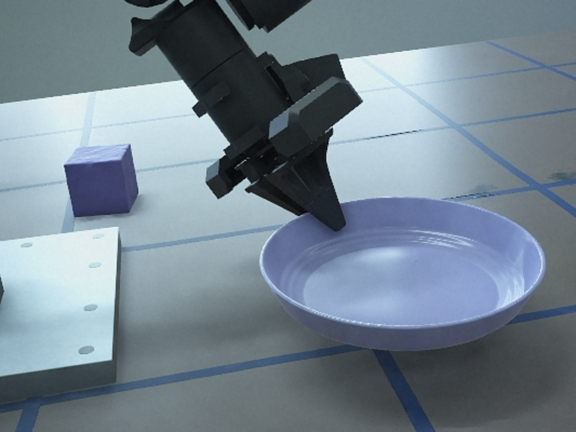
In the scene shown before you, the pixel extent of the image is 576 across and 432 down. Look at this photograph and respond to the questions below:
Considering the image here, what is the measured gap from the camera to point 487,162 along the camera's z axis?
935 millimetres

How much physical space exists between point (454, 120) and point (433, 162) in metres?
0.168

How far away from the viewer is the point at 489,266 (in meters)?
0.621

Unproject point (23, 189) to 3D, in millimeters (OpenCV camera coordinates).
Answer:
(-314, -31, 1002)

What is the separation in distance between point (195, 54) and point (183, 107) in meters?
0.685

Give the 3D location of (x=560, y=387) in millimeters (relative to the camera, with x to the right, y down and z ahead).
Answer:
(173, 109, 532)

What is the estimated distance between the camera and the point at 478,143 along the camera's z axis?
3.285ft

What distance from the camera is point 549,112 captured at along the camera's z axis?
3.574ft

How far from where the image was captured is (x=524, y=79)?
1.263m

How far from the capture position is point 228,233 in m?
0.816

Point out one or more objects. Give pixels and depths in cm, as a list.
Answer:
- purple block (91, 171): 87.5 cm
- light purple plate (437, 248): 65.3 cm

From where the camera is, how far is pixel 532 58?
4.538 ft

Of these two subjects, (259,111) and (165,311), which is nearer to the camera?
(259,111)

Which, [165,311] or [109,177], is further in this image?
[109,177]

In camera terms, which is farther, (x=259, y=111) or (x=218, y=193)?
(x=218, y=193)

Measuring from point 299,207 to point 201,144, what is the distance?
47.0cm

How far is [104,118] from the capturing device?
4.209 ft

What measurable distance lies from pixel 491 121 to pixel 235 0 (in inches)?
21.36
